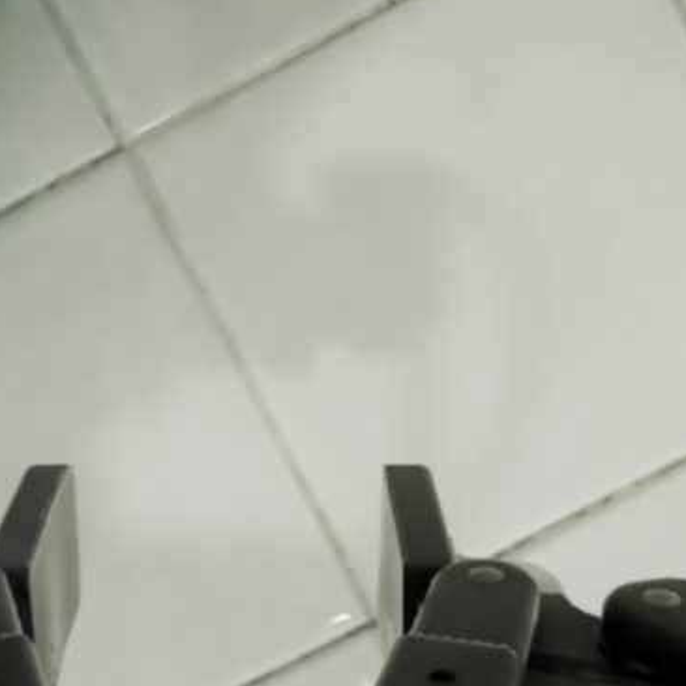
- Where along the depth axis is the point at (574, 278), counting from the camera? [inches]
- It's 10.6 inches away.
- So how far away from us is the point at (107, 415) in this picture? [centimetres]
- The point at (107, 415) sits about 26.4 centimetres away.
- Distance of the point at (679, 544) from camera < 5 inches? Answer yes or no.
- No
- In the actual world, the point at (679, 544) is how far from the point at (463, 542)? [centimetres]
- Estimated: 4.6 centimetres.
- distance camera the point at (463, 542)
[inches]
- Its depth is about 10.7 inches.
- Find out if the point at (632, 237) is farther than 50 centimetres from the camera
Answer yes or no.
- No
